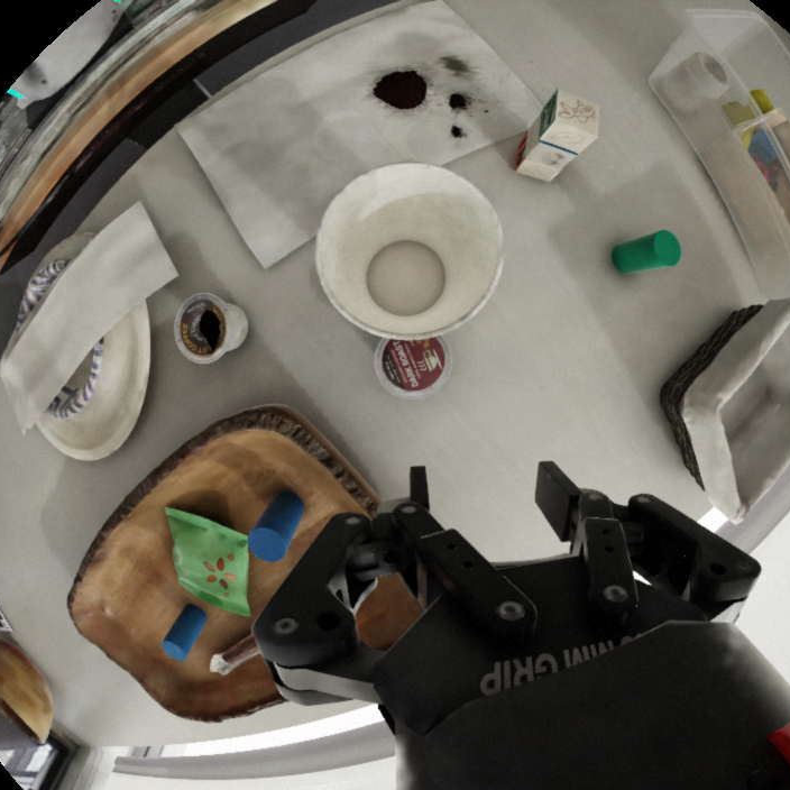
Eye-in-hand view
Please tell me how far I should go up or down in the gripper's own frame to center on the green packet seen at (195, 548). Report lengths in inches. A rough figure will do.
down: 4
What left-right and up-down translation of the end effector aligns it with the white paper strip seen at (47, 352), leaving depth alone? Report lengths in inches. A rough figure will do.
left: 14 and up: 3
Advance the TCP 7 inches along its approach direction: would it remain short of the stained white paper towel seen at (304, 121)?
no
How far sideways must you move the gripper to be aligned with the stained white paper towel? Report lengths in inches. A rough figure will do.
left: 5
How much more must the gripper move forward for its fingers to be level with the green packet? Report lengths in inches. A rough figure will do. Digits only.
3
